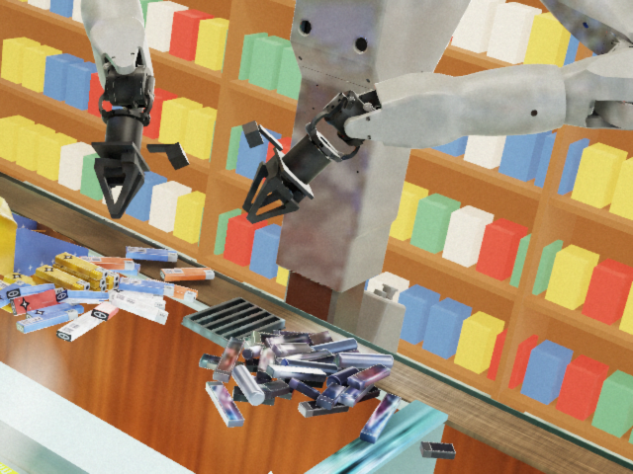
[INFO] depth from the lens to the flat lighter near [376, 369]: 1.66m.
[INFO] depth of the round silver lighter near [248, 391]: 1.56m.
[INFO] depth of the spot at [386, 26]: 2.11m.
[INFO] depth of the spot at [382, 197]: 2.33m.
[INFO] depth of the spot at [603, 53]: 1.92m.
